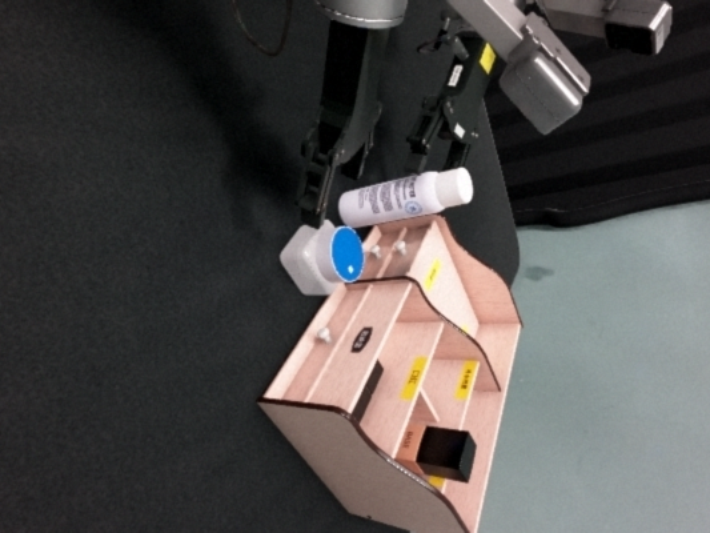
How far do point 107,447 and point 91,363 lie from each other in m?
0.06

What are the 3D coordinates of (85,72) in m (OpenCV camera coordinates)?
(-0.184, -0.132, 0.295)

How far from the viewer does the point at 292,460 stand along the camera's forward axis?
1.370 feet

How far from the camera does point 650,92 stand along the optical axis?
107.0 centimetres

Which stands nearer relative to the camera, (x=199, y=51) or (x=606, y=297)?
(x=199, y=51)

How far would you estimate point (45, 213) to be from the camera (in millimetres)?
267

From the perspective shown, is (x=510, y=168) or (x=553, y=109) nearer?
(x=553, y=109)

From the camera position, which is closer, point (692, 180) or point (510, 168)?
point (692, 180)

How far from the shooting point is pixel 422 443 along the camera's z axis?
0.40 m

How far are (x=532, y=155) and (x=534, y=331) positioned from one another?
1.946ft

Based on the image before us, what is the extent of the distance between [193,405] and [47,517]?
4.30 inches

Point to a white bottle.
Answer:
[376,203]

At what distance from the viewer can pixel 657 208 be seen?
3.738 feet

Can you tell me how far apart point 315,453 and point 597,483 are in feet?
1.29

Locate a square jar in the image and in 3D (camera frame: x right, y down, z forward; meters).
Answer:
(296, 251), at (-0.056, -0.014, 0.416)

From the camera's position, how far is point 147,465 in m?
0.30

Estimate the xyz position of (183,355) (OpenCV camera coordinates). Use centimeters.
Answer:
(-13.2, 6.8, 33.5)

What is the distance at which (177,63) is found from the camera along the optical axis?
356 millimetres

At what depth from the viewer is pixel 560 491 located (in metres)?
0.58
